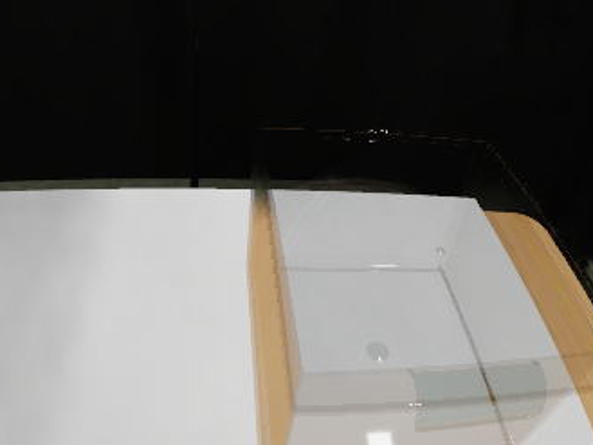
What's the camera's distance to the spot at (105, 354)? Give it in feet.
about 1.0 feet
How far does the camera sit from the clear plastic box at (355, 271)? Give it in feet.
about 0.7 feet
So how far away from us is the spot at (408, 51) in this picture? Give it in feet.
about 4.8 feet
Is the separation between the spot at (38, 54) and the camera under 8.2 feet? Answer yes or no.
yes
